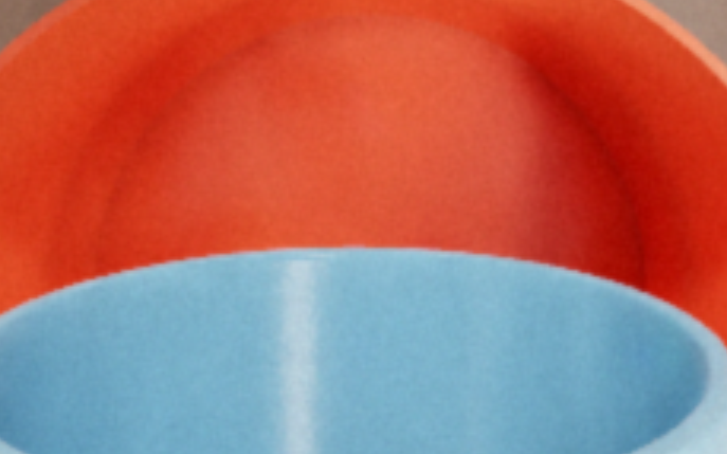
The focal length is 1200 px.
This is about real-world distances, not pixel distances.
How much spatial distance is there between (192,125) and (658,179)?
0.440ft

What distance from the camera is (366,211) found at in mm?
350

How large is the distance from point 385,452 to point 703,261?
0.180 m

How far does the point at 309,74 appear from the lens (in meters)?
0.345

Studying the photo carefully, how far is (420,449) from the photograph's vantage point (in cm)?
16.3

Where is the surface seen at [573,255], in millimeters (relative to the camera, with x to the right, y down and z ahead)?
(62, 8, 351)

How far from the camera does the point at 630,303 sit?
13.9 centimetres

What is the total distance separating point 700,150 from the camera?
27.2 cm

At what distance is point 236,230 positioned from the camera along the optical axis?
0.351 m

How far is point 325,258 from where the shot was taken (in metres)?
0.159

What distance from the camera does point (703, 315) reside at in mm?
324

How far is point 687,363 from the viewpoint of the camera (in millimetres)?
126

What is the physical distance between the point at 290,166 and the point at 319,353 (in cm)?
19.1

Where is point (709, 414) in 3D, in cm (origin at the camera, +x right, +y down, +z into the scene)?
(3.0, 1.6, 10.4)

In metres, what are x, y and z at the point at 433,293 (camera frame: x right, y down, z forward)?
(0.009, 0.009, 0.158)
